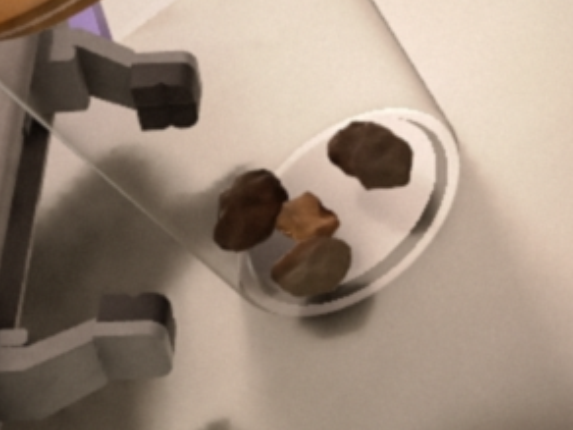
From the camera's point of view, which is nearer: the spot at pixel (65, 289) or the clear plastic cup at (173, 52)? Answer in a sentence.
Comparing how far the spot at pixel (65, 289) and the clear plastic cup at (173, 52) are from the camera, the nearer is the clear plastic cup at (173, 52).
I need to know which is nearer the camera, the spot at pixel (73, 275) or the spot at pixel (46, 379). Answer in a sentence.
The spot at pixel (73, 275) and the spot at pixel (46, 379) differ in depth, and the closer of them is the spot at pixel (46, 379).
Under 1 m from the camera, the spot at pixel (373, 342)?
yes
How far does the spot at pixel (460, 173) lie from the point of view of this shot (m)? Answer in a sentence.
The distance from the camera to the spot at pixel (460, 173) is 0.548 m.
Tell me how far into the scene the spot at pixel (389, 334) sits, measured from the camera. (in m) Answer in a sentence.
Looking through the camera, the spot at pixel (389, 334) is about 0.524 m away.
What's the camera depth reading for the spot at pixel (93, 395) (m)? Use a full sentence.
The distance from the camera to the spot at pixel (93, 395) comes out to 0.575 m.
